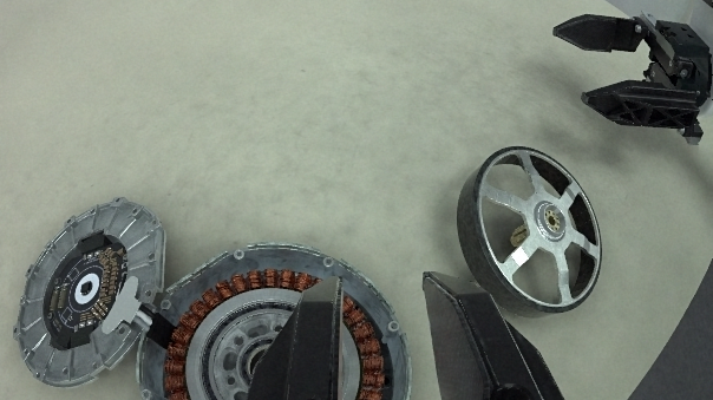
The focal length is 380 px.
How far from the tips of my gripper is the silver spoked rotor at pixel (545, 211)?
That's about 10.2 cm.
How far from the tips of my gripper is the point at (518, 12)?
That's about 40.3 cm.
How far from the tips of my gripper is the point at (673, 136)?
That's about 35.4 cm.
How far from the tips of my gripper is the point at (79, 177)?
That's about 19.5 cm.
